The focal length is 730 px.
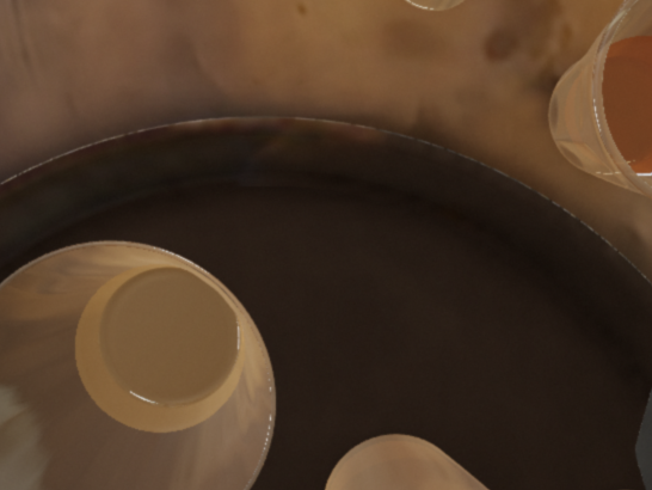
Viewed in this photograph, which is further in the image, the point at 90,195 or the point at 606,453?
the point at 606,453

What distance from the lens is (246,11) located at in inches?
9.95

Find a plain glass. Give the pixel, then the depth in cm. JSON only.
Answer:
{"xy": [93, 394], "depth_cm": 23.5}

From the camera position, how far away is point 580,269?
249 millimetres

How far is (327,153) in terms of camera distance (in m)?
0.241

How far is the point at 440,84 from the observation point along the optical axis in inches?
10.14

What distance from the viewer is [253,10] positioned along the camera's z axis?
0.253 m

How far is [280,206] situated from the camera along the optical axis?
0.256 m

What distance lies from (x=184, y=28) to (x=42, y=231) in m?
0.086

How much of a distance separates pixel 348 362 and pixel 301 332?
2.0cm

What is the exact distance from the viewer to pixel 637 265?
0.265 meters

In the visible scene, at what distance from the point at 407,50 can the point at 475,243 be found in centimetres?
7.2

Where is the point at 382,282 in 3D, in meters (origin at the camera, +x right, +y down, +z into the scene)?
(0.020, 0.013, 0.259)

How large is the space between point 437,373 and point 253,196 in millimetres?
90

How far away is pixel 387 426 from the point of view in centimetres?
26.3

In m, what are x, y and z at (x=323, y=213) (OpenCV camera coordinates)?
(-0.001, -0.011, 0.256)
